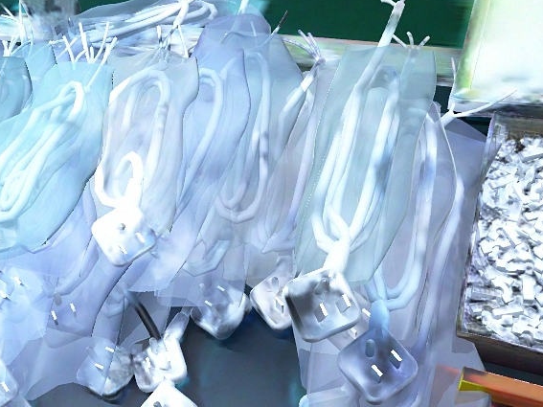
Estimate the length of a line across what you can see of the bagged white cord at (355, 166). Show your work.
Real size ≈ 6.0 cm
Endpoints: (313, 157), (412, 180)
Size in pixels = sqrt((412 - 313)^2 + (180 - 157)^2) = 102 px
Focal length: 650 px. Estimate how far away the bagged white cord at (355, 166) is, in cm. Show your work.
Distance = focal length * real size / size in pixels = 650 * 6.0 / 102 = 38.2 cm
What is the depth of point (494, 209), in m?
0.441
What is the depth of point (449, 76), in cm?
53.4
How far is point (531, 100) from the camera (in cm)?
47.4
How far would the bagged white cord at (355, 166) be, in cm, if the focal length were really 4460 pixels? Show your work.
Distance = focal length * real size / size in pixels = 4460 * 6.0 / 102 = 262.4 cm
